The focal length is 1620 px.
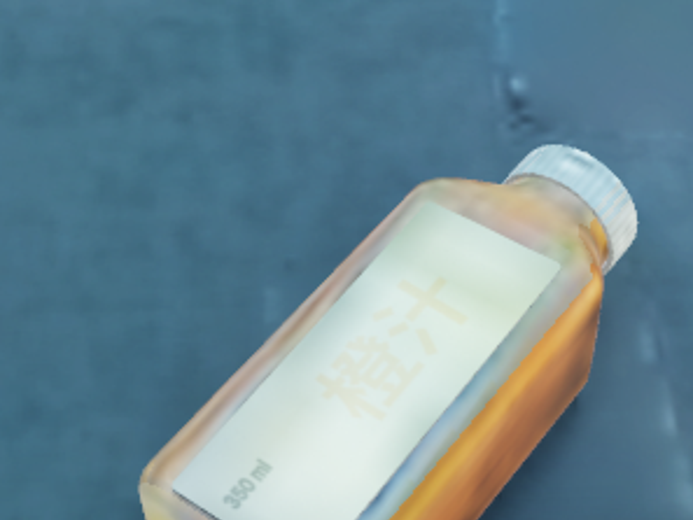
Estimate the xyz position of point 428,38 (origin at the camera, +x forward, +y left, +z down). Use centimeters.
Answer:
(55.1, -2.8, -7.5)

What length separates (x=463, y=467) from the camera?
38.8cm

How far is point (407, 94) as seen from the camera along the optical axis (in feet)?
1.755

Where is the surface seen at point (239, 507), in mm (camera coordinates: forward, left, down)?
(368, 24, 56)

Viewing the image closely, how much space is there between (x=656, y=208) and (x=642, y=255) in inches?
0.78

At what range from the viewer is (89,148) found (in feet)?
1.717

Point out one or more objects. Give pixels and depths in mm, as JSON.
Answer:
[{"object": "orange bottle", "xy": [477, 325], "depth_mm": 398}]

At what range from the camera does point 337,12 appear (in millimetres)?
560

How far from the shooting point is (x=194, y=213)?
505 mm

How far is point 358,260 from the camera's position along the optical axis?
1.361 ft

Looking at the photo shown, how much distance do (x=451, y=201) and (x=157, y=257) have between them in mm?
110

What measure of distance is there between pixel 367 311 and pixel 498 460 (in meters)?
0.052

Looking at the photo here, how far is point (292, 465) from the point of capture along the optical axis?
374mm

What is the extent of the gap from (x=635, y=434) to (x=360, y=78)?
0.162m

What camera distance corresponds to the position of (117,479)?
445 mm
